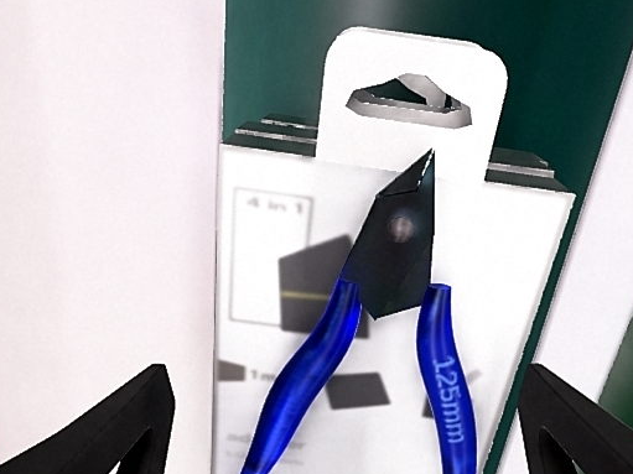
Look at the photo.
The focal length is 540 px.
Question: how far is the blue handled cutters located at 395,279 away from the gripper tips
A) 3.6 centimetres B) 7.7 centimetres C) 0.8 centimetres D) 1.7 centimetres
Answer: A

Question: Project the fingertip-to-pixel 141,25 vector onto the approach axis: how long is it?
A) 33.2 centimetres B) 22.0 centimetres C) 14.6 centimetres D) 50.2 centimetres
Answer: C

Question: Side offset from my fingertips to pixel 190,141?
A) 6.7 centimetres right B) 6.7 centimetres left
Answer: B

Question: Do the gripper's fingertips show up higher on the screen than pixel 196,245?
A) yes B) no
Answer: B

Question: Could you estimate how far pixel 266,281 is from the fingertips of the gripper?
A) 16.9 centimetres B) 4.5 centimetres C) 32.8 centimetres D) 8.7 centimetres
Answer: B

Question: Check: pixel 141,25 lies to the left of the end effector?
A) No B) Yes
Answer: B

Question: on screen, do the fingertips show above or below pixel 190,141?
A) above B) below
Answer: B

